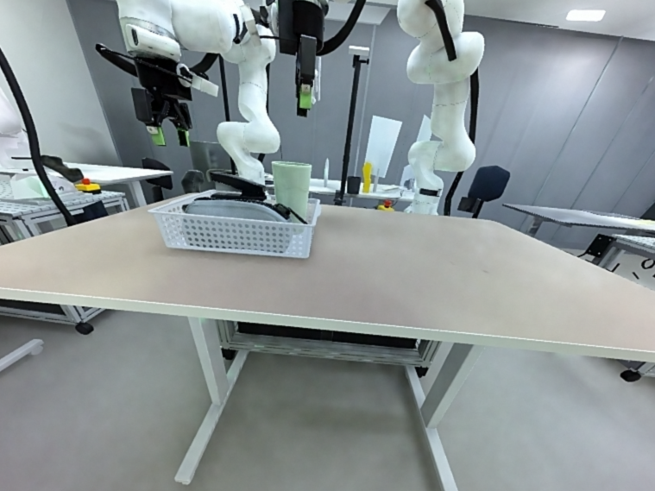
Operator: Okay, point (x=82, y=407) versus point (x=409, y=485): which one's closer to the camera? Reply in plain English.
Robot: That's point (x=409, y=485).
Operator: Does the white basket at (x=298, y=245) fall at a range of less than 21 centimetres from the camera? Return a boolean.
Robot: false
Operator: how far away is the white basket at (x=298, y=245) from point (x=285, y=365)
Reply in plain English.
Robot: Just about 100.0 centimetres.
Operator: Determine whether point (x=78, y=177) is positioned farther from the camera than point (x=336, y=292). Return a boolean.
Robot: true
